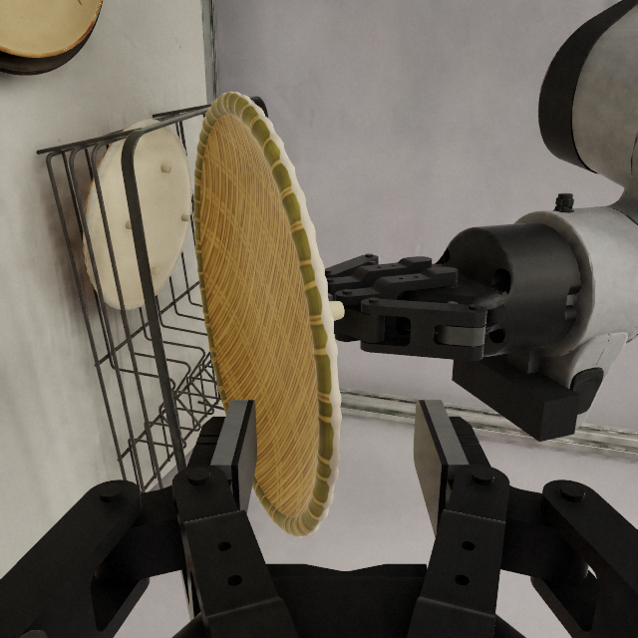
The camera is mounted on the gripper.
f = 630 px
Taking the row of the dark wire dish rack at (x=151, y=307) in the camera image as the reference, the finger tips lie below it.
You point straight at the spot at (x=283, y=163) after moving 0.6 inches to the left and 2.9 inches up.
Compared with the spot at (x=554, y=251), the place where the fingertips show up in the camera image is lower.
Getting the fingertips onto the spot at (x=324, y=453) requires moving 0.1 inches to the left, 0.4 inches down and 0.3 inches forward.
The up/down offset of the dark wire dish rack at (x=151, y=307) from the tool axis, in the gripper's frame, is 2.7 inches down.
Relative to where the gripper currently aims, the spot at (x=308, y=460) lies 0.4 inches to the left and 1.6 inches down.
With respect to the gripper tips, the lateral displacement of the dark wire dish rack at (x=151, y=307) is 5.5 inches to the left.
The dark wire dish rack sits 19.7 inches from the camera.
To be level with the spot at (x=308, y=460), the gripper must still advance 1.9 inches.
